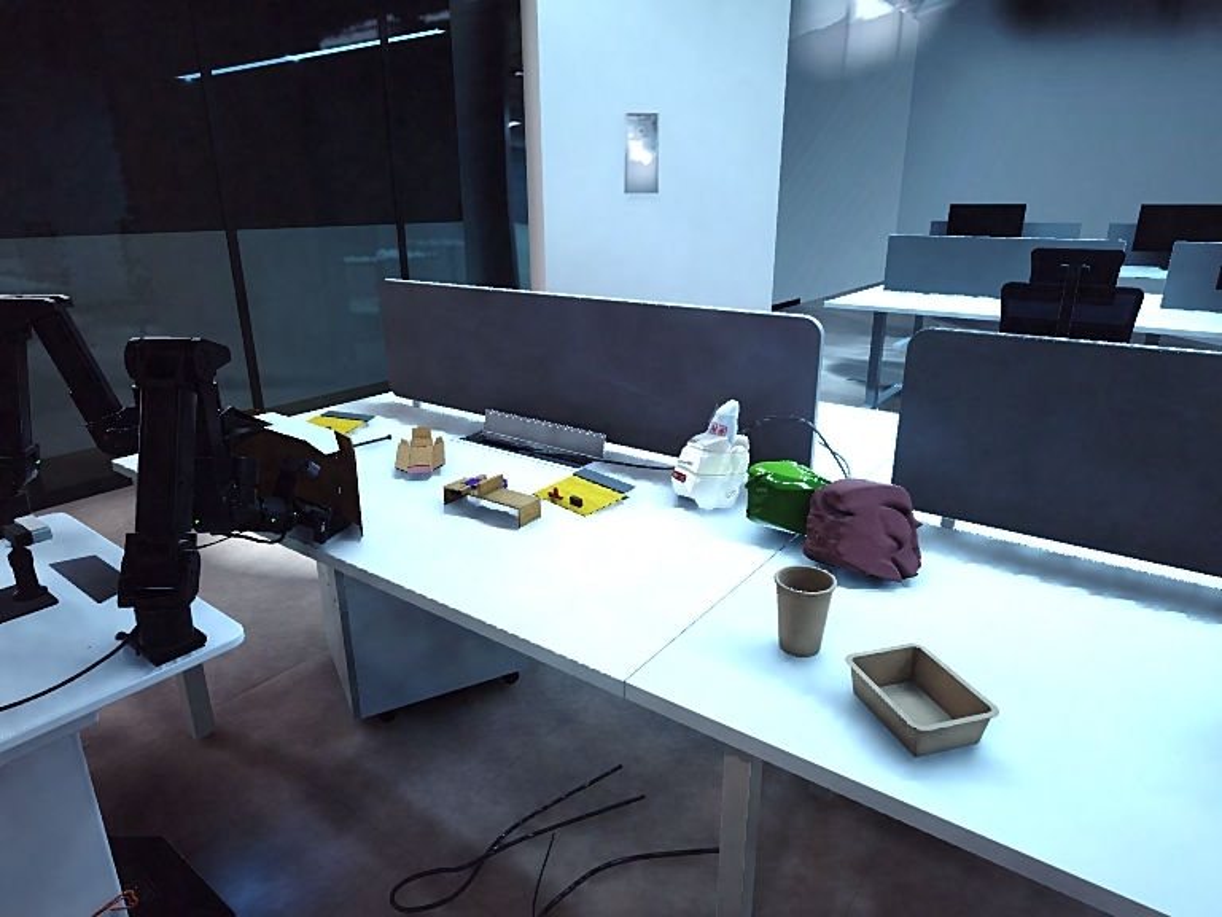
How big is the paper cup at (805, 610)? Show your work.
True size ≈ 11.5 cm
Edge pixels: (805, 565), (805, 657)
Size in the image = 657 - 565 = 92 px
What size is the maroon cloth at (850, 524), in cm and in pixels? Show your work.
True size ≈ 16.5 cm
Edge pixels: (808, 515), (917, 538)
Size in the image = sqrt((917 - 808)^2 + (538 - 515)^2) = 111 px
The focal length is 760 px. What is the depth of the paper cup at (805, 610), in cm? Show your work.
Distance = focal length * true size / size in the image = 760 * 11.5 / 92 = 95.0 cm
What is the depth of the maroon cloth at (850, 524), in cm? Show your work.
Distance = focal length * true size / size in the image = 760 * 16.5 / 111 = 113.0 cm
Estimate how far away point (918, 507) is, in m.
1.35
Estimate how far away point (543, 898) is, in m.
1.50
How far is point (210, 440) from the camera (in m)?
1.08
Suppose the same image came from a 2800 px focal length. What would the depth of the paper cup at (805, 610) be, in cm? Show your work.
Distance = focal length * true size / size in the image = 2800 * 11.5 / 92 = 350.0 cm
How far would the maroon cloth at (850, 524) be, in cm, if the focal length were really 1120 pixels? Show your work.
Distance = focal length * true size / size in the image = 1120 * 16.5 / 111 = 166.5 cm
